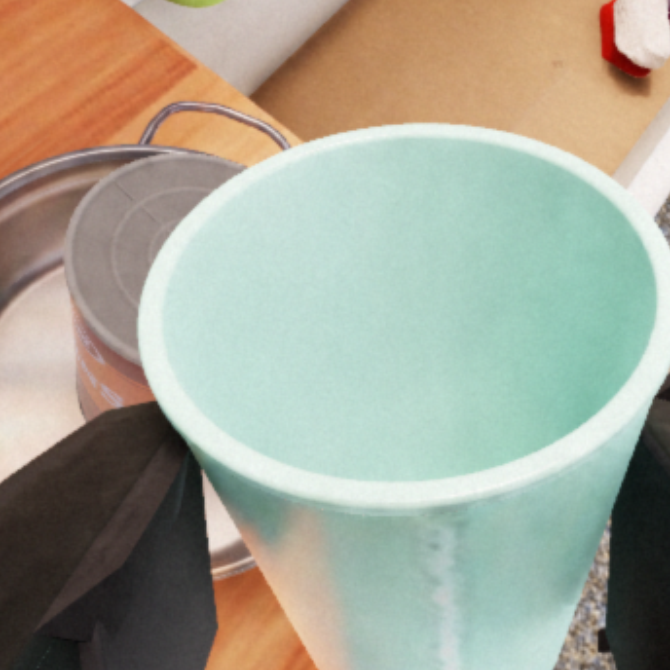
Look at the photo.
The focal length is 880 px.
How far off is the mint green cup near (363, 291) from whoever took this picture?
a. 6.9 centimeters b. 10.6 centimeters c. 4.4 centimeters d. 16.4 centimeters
b. 10.6 centimeters
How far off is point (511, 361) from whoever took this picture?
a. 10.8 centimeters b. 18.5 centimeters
a. 10.8 centimeters
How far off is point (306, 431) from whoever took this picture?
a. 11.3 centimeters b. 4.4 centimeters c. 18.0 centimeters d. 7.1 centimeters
a. 11.3 centimeters
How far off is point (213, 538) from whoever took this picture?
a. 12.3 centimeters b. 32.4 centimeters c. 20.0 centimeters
c. 20.0 centimeters
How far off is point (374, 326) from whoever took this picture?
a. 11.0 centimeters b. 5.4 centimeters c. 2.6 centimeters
a. 11.0 centimeters
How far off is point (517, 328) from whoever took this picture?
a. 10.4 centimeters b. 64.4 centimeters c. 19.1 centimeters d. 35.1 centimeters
a. 10.4 centimeters
